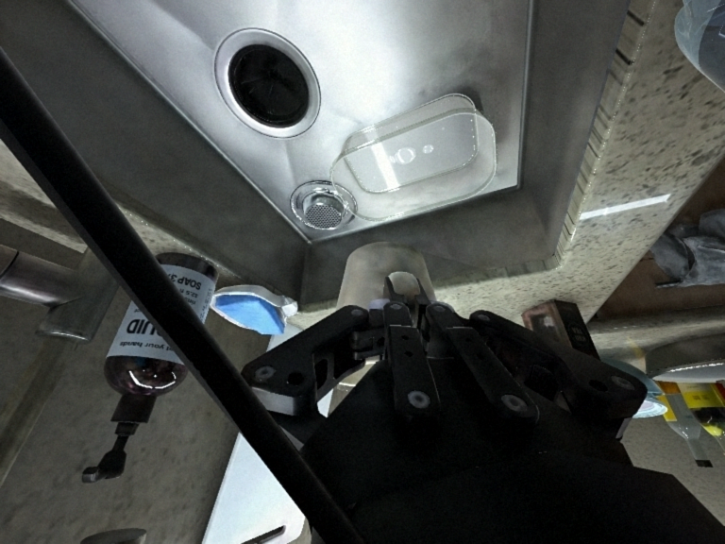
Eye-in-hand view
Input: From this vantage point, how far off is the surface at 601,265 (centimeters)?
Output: roughly 34.7 cm
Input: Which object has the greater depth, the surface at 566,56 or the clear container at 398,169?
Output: the clear container at 398,169
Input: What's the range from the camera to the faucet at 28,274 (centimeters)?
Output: roughly 23.2 cm
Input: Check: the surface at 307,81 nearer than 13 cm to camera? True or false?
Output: false
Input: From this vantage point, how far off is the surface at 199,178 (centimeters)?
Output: roughly 34.6 cm
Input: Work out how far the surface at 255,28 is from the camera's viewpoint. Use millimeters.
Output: roughly 272 mm
